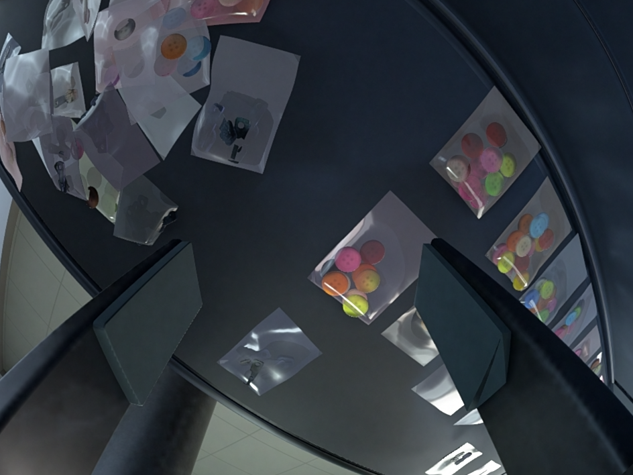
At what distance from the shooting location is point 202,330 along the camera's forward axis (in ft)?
0.611

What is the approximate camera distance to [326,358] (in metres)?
0.192

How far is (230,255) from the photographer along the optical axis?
0.557ft

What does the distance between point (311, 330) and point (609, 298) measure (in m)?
0.286

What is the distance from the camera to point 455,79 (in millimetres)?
138

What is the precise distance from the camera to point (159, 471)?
273 millimetres

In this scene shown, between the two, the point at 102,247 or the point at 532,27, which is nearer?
the point at 532,27

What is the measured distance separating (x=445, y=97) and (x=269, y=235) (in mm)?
130

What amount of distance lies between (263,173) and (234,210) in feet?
0.091

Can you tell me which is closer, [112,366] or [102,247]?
[112,366]

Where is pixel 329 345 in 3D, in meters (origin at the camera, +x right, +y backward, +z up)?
(0.009, -0.189, -0.073)

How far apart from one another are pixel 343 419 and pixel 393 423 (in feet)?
0.155

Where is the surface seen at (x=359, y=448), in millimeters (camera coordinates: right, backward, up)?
(44, -228, -204)

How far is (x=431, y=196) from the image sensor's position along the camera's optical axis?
0.521 ft

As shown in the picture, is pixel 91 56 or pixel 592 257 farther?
pixel 592 257

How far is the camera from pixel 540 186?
0.155 metres

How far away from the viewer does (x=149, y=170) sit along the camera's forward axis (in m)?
0.154

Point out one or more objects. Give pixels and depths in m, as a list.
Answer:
- button packet (527, 247): 0.157 m
